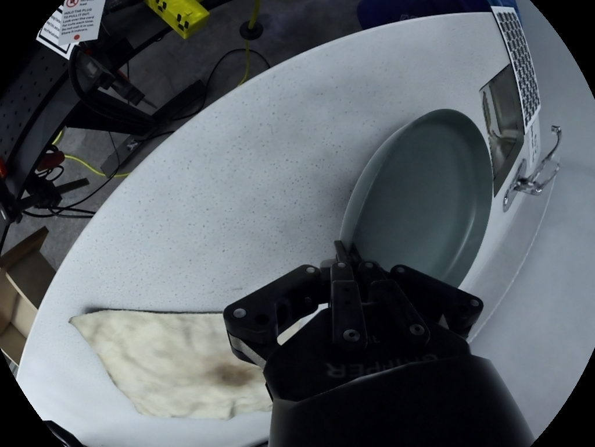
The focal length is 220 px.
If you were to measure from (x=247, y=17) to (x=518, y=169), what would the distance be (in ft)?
4.199

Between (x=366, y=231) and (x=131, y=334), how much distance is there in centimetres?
28.4

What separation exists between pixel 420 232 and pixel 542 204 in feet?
2.417

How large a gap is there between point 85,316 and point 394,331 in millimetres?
290

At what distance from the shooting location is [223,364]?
0.814 ft

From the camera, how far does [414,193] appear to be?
0.628 feet

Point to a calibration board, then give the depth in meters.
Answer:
(526, 119), 0.366 meters

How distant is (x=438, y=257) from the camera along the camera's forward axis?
248 millimetres

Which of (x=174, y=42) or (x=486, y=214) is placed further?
(x=174, y=42)

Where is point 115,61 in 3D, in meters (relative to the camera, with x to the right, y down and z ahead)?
(-0.210, -0.186, 0.144)

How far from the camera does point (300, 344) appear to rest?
0.073 m

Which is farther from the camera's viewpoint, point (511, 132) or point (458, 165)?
point (511, 132)

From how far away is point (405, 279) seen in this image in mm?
109

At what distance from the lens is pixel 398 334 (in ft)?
0.230

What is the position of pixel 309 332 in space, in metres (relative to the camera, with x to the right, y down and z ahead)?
(0.005, 0.042, 0.078)

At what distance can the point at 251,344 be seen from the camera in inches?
3.10

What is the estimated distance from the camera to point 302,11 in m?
0.803

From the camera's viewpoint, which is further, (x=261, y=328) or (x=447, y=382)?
(x=261, y=328)
